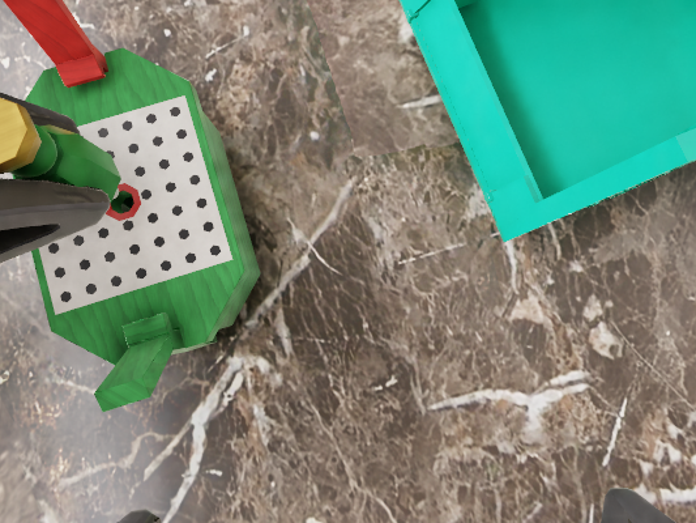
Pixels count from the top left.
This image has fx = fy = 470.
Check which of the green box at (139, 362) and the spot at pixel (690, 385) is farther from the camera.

The spot at pixel (690, 385)

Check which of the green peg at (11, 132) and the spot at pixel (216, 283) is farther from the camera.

The spot at pixel (216, 283)

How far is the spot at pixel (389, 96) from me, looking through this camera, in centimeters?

22.0 cm

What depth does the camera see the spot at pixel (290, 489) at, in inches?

8.0 in

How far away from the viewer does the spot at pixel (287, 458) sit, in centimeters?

20.4 cm

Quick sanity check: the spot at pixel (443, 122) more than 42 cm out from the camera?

Nope

